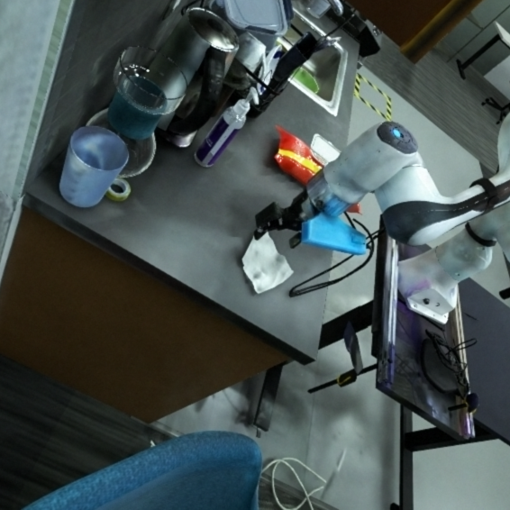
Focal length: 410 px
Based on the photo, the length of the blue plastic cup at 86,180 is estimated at 137 millimetres.
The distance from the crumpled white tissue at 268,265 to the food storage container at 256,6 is 664 millimetres.
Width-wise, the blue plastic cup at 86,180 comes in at 83 millimetres.
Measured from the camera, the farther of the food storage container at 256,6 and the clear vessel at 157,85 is the food storage container.
